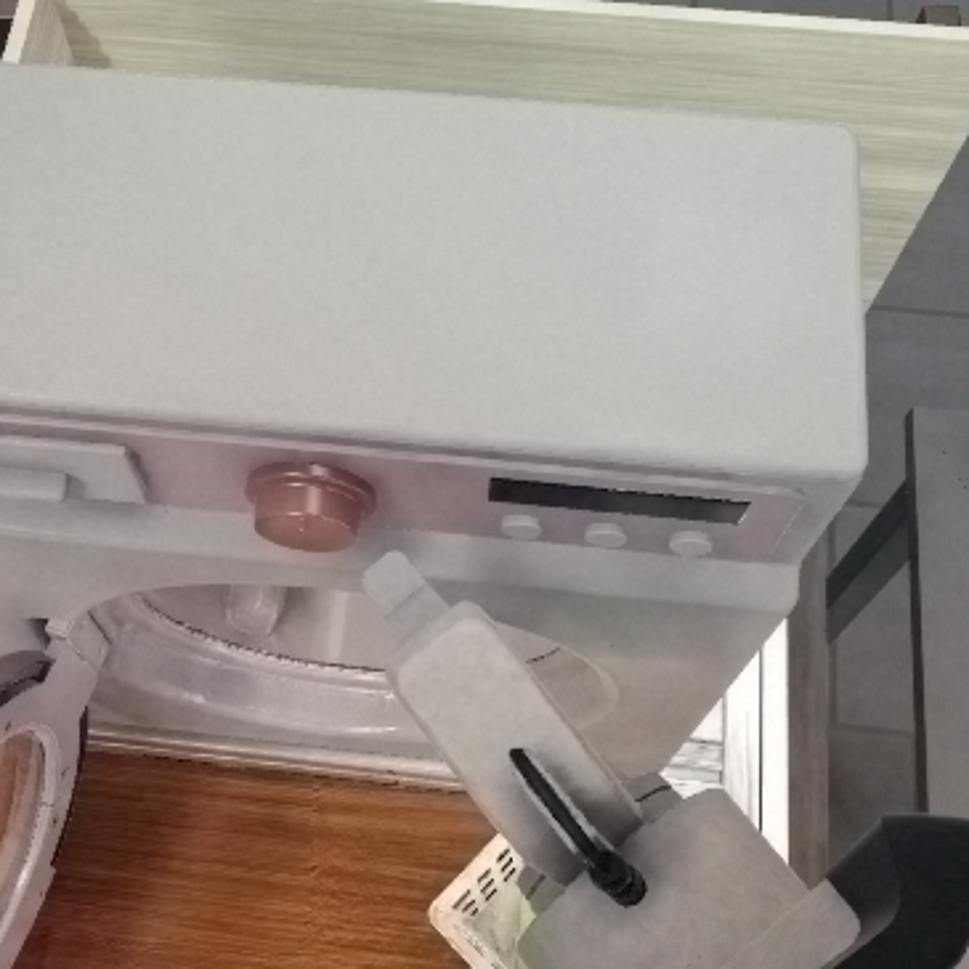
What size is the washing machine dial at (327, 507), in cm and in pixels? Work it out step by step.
Real size ≈ 4.5 cm
Edges: (254, 507), (376, 507)
Size in the image = 376 - 254 = 122 px
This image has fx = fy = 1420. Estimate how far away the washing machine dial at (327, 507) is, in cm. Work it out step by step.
Depth = focal length × real size / size in the image = 1420 × 4.5 / 122 = 52.4 cm
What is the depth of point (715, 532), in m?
0.521
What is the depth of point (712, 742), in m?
0.871
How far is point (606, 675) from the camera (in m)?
0.657
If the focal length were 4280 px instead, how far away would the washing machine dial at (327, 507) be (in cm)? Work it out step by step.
Depth = focal length × real size / size in the image = 4280 × 4.5 / 122 = 157.9 cm
